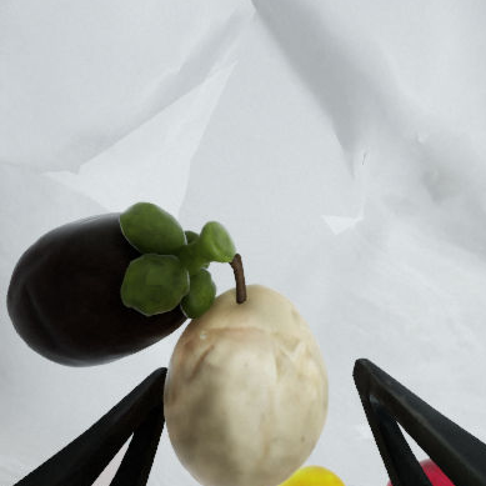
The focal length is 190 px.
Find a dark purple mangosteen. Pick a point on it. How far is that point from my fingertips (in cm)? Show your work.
Where the fingertips would meet: pixel (262, 371), depth ~ 9.0 cm
Dark purple mangosteen: pixel (128, 287), depth ~ 5.0 cm
Ahead = object depth - fingertip depth = 5.0 - 9.0 = -4.0 cm
Right of the fingertips ~ -3.7 cm
Down from the fingertips ~ -4.5 cm
Distance = sqrt(ahead**2 + right**2 + down**2) = sqrt((-4.0)**2 + (-3.7)**2 + (-4.5)**2) = 7.1 cm
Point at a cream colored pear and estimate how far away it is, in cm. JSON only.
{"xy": [255, 416], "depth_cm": 5.5}
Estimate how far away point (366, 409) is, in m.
0.080
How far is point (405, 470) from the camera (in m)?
0.065
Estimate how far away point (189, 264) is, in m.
0.063
